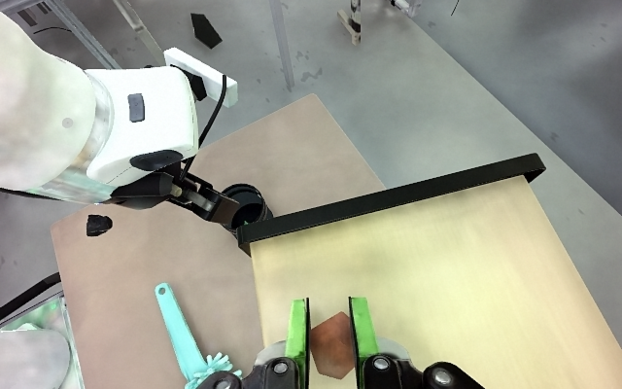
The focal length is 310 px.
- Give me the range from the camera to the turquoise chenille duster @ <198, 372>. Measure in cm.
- 44.5 cm
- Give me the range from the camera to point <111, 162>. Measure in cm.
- 19.7 cm
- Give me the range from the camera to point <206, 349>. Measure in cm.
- 50.4 cm
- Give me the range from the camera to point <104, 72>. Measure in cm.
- 21.2 cm
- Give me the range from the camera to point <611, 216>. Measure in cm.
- 138.1 cm
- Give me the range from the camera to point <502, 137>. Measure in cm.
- 157.4 cm
